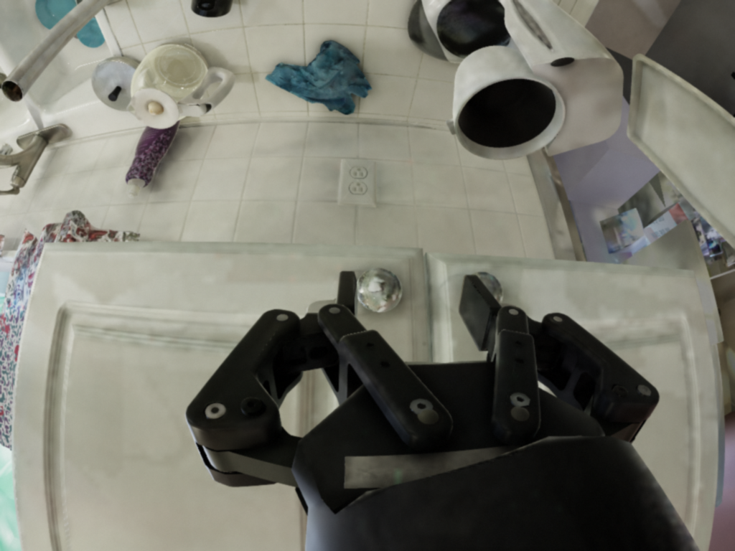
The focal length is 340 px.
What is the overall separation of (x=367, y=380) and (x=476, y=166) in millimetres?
715

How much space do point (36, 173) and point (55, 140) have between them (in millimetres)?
113

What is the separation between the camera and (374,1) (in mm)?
445

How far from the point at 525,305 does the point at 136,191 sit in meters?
0.69

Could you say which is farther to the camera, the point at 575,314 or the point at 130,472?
the point at 575,314

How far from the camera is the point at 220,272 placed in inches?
9.42

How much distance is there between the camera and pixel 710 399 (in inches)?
9.03

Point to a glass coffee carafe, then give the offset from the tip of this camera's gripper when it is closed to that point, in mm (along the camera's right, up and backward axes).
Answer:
[163,82], offset (-371, 337, -272)

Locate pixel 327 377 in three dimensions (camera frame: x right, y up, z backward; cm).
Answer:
(-1.5, -3.7, -12.1)

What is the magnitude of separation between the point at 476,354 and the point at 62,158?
3.580 feet

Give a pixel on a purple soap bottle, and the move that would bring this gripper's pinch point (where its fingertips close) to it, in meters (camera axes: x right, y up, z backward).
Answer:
(146, 151), offset (-0.484, 0.268, -0.405)

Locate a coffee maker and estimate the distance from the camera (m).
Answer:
(535, 95), 0.354 m

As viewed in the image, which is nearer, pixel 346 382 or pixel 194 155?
pixel 346 382

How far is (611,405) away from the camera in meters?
0.08

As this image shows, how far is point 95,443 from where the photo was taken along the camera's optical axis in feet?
0.59

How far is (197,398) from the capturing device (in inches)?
2.95

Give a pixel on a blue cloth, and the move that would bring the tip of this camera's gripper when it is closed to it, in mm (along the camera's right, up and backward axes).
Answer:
(324, 85), offset (-103, 370, -403)

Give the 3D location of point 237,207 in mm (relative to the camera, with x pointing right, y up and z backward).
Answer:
(-250, 131, -615)

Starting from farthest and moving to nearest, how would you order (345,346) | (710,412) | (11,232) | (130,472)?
(11,232)
(710,412)
(130,472)
(345,346)

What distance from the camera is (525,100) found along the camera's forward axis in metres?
0.37

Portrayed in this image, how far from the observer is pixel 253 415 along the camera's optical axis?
72mm
